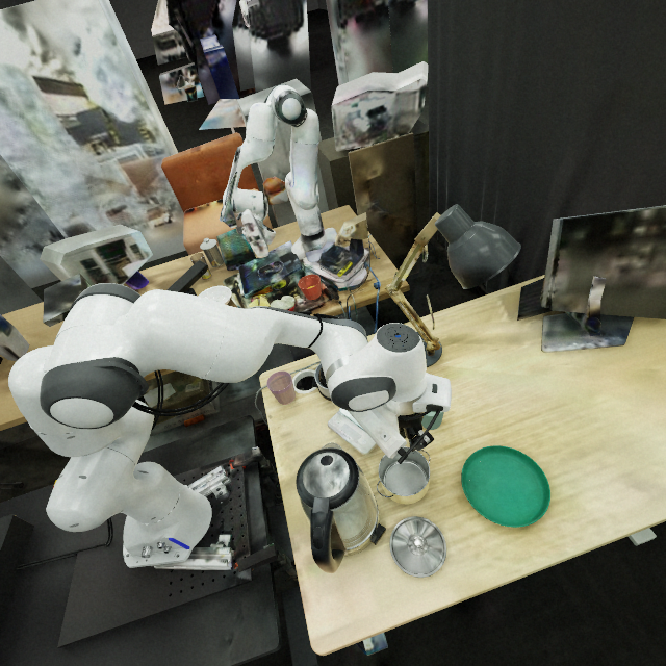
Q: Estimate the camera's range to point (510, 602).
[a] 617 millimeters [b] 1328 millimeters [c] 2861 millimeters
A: b
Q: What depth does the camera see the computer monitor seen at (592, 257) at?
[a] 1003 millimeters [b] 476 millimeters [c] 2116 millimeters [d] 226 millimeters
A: a
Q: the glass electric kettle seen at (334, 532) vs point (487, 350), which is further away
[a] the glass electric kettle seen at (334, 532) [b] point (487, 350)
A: b
